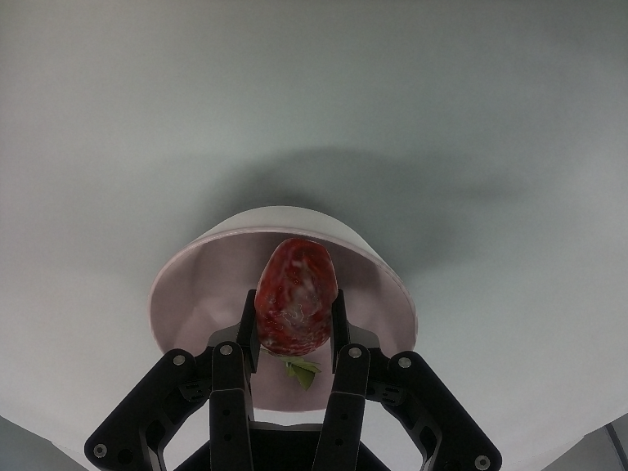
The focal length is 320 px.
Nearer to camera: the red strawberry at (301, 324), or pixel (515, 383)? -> red strawberry at (301, 324)
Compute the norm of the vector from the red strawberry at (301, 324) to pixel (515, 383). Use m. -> 0.247
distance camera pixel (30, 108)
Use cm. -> 11.5
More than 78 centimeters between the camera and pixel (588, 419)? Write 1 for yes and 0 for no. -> 0
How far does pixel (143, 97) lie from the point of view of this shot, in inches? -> 4.7
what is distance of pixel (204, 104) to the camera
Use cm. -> 12.3
